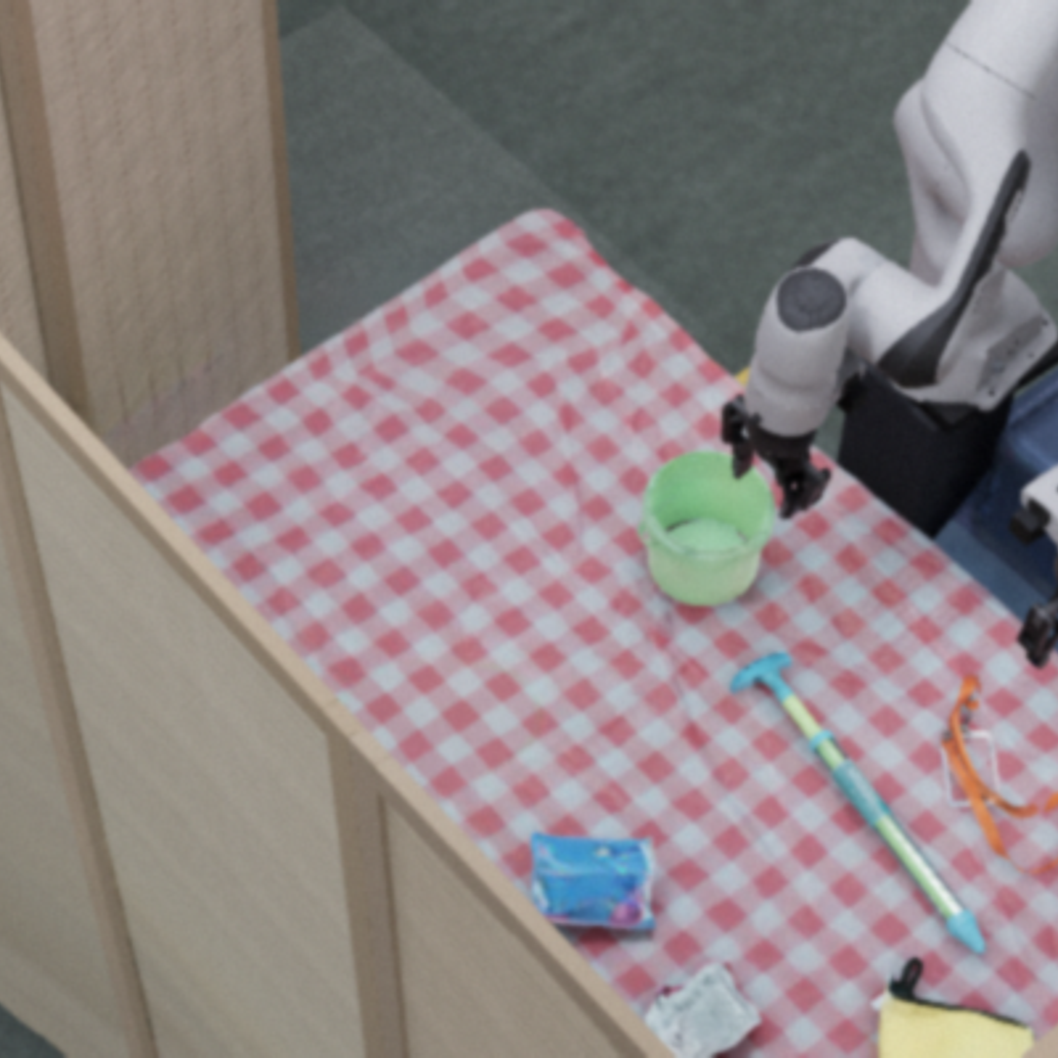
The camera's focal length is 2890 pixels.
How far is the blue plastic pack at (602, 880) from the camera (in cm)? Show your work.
Real size ≈ 12.4 cm
Edge pixels: (532, 877), (650, 883)
Size in the image = sqrt((650 - 532)^2 + (883 - 877)^2) = 118 px
Depth = focal length * real size / size in the image = 2890 * 12.4 / 118 = 303.7 cm
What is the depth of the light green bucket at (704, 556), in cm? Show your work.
Real size ≈ 13.9 cm
Edge pixels: (643, 504), (761, 549)
Size in the image = sqrt((761 - 643)^2 + (549 - 504)^2) = 126 px
Depth = focal length * real size / size in the image = 2890 * 13.9 / 126 = 318.8 cm
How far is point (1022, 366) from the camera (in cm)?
345.1
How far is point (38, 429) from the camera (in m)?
2.24
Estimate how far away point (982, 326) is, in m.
3.34
